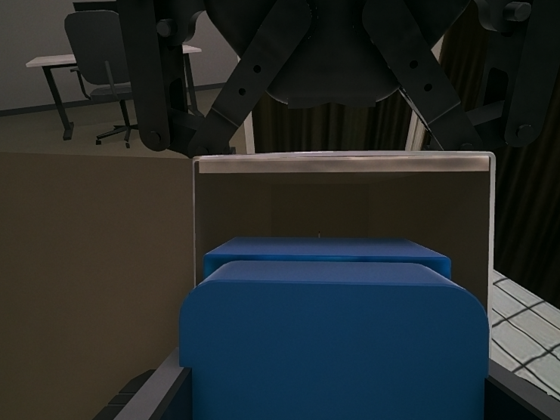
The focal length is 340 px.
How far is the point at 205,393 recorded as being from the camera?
6.7 centimetres

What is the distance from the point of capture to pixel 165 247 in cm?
9.4

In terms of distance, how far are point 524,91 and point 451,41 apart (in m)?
0.785

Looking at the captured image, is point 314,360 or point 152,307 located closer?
point 314,360

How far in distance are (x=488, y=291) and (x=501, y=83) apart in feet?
0.277

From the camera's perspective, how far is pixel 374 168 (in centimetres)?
9.2

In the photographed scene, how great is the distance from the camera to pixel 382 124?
2.973 feet

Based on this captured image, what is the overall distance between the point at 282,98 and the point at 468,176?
0.217 ft

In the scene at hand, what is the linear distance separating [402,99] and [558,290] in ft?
1.757

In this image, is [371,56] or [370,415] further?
[371,56]

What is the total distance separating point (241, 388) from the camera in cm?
6.6

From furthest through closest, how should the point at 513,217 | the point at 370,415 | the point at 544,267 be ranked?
the point at 513,217 > the point at 544,267 > the point at 370,415

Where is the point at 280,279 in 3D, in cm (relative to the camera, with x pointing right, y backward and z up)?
(0.0, -6.6, -1.3)

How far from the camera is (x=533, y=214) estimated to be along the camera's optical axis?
0.627 m

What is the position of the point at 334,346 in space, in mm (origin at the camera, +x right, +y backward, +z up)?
(10, -65, -26)

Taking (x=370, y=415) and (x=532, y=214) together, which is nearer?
(x=370, y=415)

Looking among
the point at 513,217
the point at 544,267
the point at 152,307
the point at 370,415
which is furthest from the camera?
the point at 513,217

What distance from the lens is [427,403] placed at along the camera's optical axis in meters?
0.064

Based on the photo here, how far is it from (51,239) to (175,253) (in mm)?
30

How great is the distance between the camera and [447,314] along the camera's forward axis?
6.3 cm

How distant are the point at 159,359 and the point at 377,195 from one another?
187 millimetres

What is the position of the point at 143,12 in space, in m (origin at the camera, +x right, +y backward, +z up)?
(-0.044, -0.108, 0.063)

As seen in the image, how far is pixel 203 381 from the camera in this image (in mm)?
67
